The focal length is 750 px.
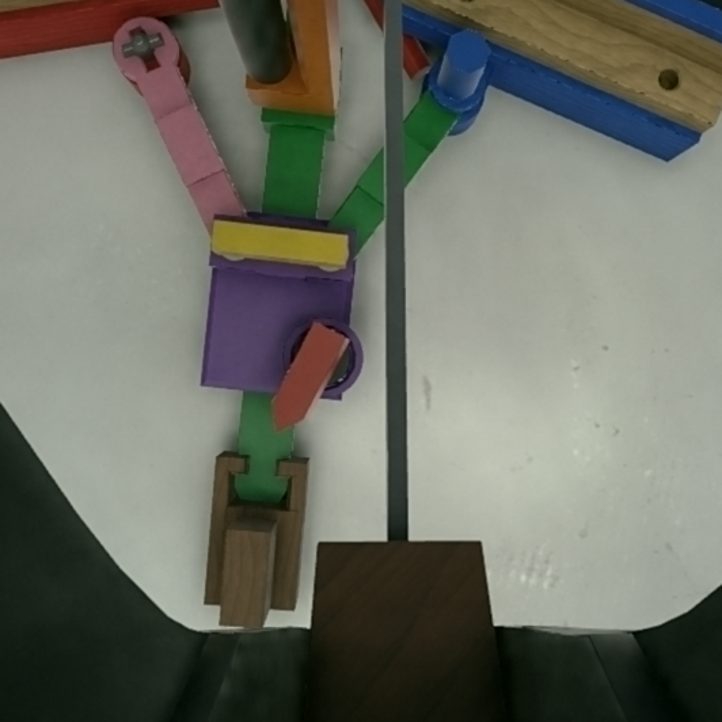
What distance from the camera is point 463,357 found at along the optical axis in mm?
351

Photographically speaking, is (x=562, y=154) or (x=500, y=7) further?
(x=562, y=154)

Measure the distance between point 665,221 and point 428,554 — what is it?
0.301 m

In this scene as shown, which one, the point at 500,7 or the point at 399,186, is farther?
the point at 500,7

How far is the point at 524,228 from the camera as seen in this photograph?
1.153ft

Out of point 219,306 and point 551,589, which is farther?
point 551,589

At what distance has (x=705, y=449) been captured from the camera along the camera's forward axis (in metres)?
0.352

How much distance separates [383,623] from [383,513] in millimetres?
265

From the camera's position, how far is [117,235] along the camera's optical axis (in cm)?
35.0

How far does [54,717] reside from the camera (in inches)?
1.12

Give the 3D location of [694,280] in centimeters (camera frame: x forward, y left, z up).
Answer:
(35.2, -15.7, 3.8)

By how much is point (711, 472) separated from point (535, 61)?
20.5 centimetres

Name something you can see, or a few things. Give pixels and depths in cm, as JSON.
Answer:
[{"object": "pink link", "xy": [192, 136], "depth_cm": 32.1}, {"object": "stepped wooden block", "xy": [566, 29], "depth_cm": 30.7}, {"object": "brown slotted block", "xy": [261, 543], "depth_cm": 30.6}]

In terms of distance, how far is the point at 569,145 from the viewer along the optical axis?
351 mm

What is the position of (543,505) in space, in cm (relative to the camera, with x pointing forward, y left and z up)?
(35.2, -8.6, -6.8)

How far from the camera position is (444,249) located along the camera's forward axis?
13.83 inches

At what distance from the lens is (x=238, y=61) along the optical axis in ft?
1.150

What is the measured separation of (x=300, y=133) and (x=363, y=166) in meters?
0.033
